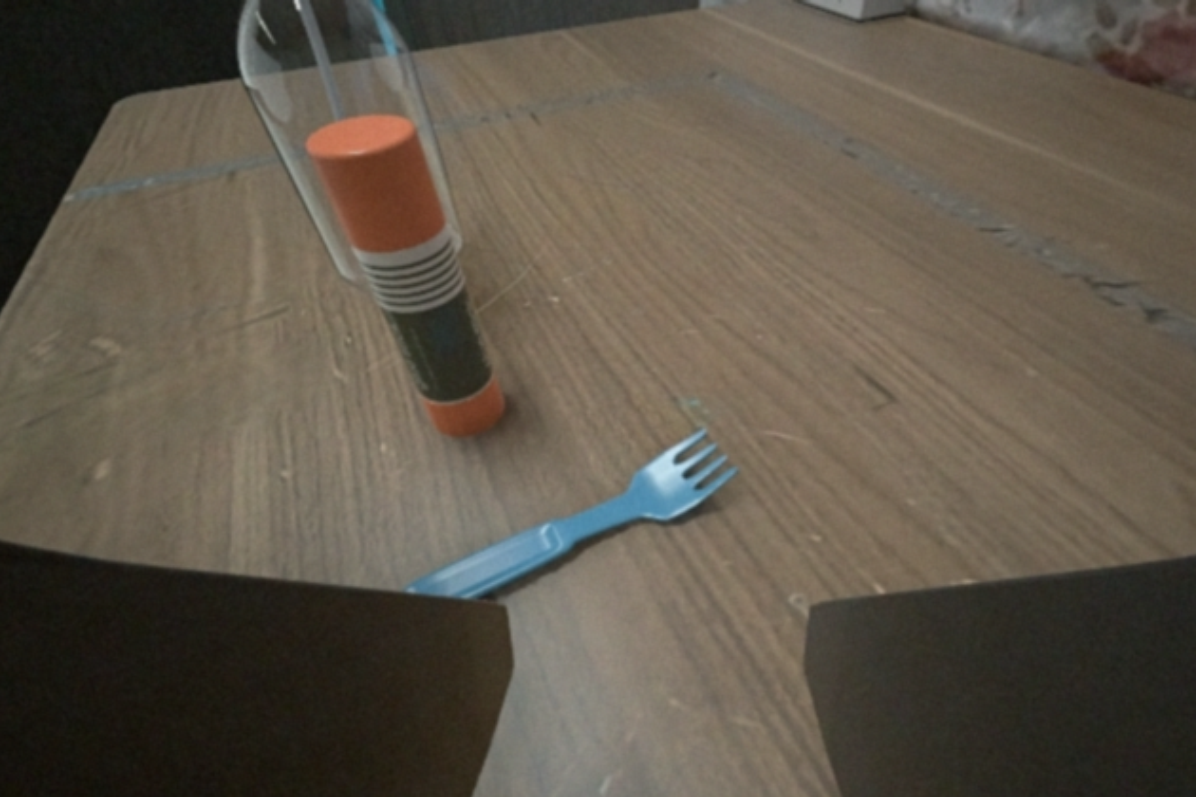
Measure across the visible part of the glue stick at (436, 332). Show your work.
True size ≈ 2.6 cm
Opposite edges: (397, 345), (478, 319)
Size in pixels = √((478 − 397)² + (345 − 319)²) = 85 px
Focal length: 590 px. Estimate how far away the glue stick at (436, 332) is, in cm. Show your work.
Distance from the camera = focal length × true size / size in pixels = 590 × 2.6 / 85 = 18.0 cm
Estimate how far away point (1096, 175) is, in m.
0.345
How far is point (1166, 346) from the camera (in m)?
0.237
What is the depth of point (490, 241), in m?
0.311
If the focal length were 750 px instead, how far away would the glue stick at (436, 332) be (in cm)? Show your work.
Distance from the camera = focal length × true size / size in pixels = 750 × 2.6 / 85 = 22.9 cm
